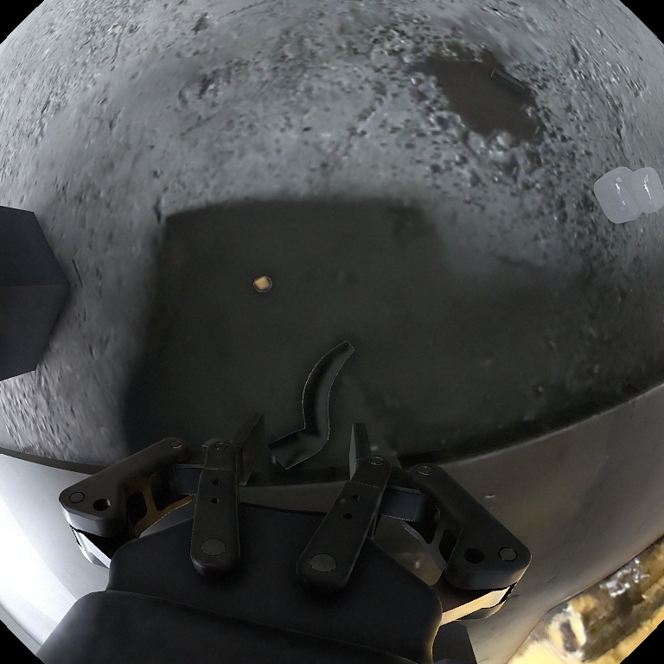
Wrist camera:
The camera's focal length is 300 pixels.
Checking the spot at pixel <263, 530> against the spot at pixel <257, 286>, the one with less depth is the spot at pixel <263, 530>.
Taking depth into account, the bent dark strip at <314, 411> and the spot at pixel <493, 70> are 13.2 inches apart.
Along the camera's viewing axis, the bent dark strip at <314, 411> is 8.3 inches out.
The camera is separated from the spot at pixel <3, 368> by 6.8 inches.
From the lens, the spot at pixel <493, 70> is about 6.8 inches away.
